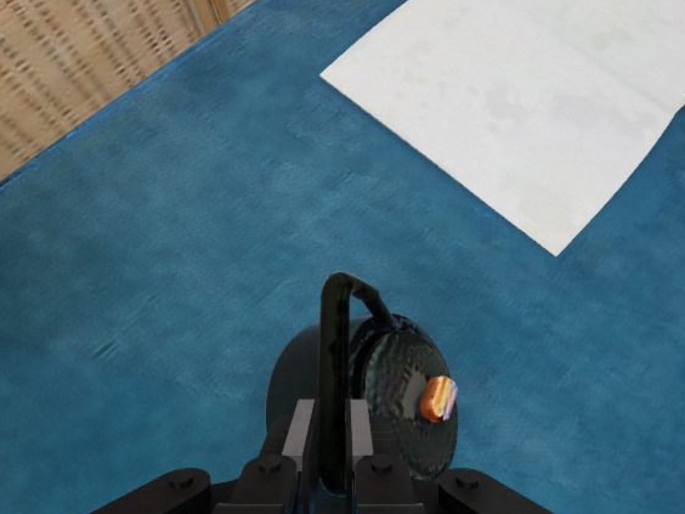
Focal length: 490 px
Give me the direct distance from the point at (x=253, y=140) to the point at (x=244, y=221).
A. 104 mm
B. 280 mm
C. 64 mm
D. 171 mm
C
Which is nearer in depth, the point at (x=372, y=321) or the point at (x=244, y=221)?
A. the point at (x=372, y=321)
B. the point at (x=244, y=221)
A
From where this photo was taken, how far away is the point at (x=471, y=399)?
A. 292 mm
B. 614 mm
A
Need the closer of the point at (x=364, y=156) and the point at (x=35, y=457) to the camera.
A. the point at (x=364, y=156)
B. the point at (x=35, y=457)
B
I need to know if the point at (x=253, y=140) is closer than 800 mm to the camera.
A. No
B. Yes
B
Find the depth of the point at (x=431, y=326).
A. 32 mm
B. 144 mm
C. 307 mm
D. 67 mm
C
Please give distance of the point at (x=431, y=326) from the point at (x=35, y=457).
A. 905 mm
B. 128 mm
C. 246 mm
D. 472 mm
C
